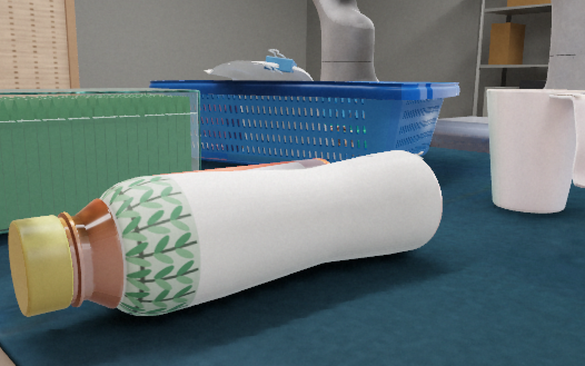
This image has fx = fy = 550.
For this image, determine the depth of pixel (299, 333). Measure in inches. Answer in JSON.
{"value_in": 9.3}
For this image, determine the depth of pixel (300, 108). Measure in inches. Answer in JSON.
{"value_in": 23.9}
For this image, determine the depth of the blue basket at (393, 102). Measure in inches. Answer in JSON.
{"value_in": 22.2}
For this image, determine the depth of the binder clip at (280, 61). Measure in inches. Answer in JSON.
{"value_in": 22.8}
For this image, determine the depth of the white bottle at (265, 217). Measure in inches. Answer in JSON.
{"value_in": 9.9}
For this image, determine the depth of the white mug at (542, 147). Measure in inches. Answer in JSON.
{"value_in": 17.1}
